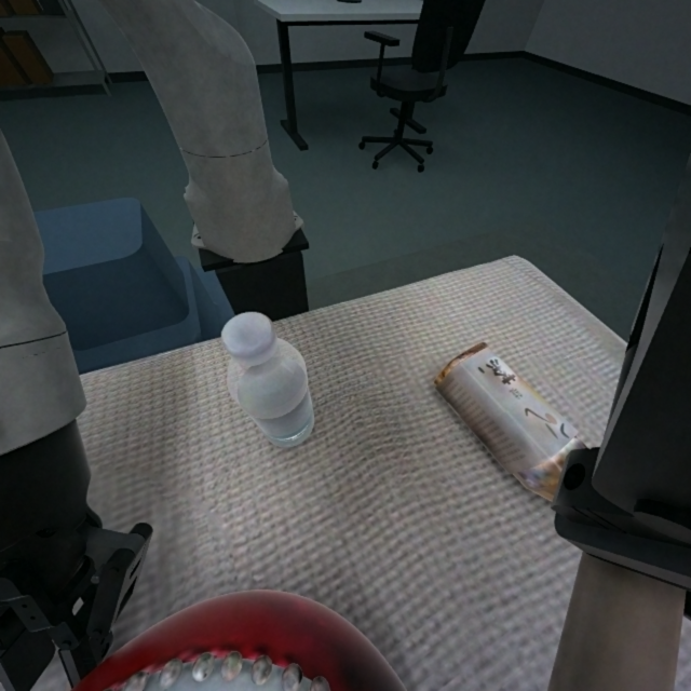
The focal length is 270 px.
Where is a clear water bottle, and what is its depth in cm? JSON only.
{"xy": [268, 384], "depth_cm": 17.0}
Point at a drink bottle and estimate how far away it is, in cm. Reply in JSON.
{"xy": [474, 384], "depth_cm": 25.8}
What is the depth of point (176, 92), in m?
0.263
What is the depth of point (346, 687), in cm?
11.8
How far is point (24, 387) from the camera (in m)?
0.121
